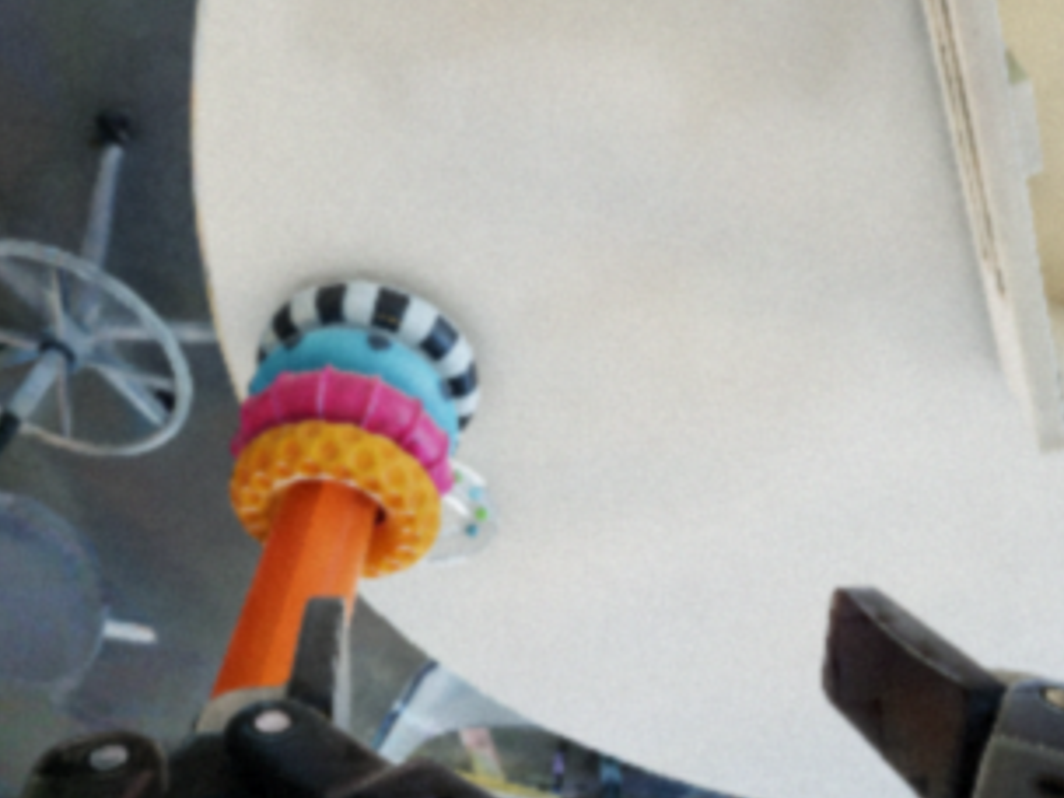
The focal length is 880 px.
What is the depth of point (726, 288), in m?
0.368
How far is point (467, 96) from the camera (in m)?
0.325
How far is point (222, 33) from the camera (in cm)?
32.2
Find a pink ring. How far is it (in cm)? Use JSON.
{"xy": [400, 414], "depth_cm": 34.8}
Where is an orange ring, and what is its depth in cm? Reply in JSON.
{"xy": [313, 453], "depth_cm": 33.1}
